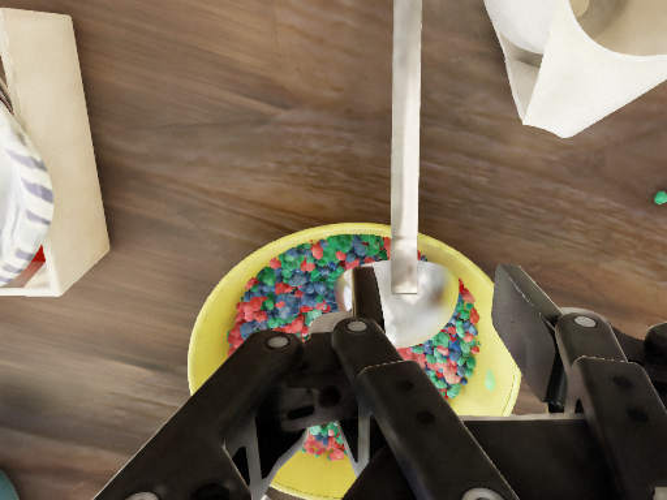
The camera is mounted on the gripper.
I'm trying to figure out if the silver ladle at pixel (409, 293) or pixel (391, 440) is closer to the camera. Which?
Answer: Pixel (391, 440) is nearer.
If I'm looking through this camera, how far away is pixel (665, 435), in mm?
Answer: Maybe 80 mm.
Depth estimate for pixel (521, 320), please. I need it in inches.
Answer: Somewhere near 5.6 in.
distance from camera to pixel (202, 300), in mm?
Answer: 332 mm, roughly.
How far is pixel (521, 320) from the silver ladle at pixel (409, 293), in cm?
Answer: Roughly 9.6 cm in a straight line.
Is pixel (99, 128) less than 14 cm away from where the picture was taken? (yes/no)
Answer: No
